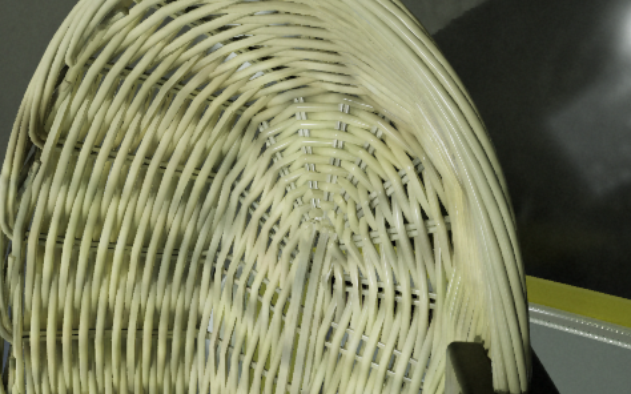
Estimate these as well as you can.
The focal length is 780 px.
camera depth of the pale yellow wicker basket located at (x=117, y=380)	0.256 m
the surface at (x=499, y=140) depth from viewpoint	0.298 m
distance between the surface at (x=380, y=392) and the surface at (x=52, y=258)	0.104 m
the surface at (x=621, y=164) range from camera	0.274 m
the surface at (x=479, y=204) depth value	0.135 m
